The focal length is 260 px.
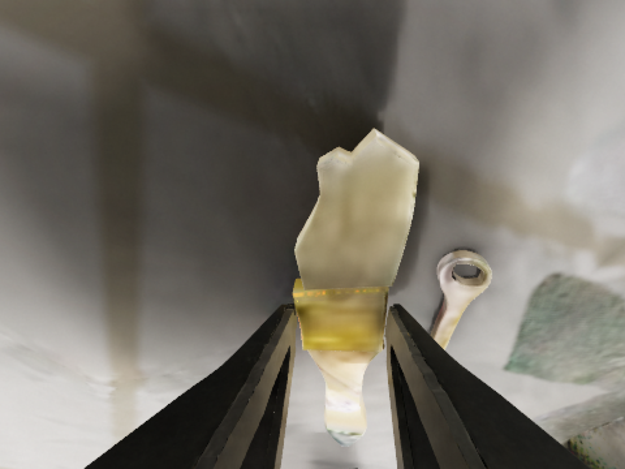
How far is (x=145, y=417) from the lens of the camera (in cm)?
22.7

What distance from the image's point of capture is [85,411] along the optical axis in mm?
226

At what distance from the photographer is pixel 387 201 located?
6.8cm

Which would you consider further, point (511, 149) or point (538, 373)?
point (538, 373)

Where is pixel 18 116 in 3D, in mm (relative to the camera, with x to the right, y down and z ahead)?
(-104, -43, 112)

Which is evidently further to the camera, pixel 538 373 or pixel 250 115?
pixel 538 373

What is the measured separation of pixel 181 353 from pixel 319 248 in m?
0.150

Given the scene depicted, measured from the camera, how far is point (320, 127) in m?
0.100

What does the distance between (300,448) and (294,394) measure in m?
0.090

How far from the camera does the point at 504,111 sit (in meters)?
0.089

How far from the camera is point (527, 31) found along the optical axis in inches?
3.03

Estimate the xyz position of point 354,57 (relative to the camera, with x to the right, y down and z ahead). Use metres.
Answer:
(0.016, -0.059, 0.088)

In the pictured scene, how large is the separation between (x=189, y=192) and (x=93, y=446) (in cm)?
27.9

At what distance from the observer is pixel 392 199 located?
68 mm

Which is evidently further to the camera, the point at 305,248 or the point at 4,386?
the point at 4,386

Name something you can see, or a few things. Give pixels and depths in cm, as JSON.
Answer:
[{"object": "paintbrush", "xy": [344, 272], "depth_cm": 8.2}]

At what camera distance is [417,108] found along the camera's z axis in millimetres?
93

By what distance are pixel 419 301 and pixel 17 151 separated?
0.188 metres
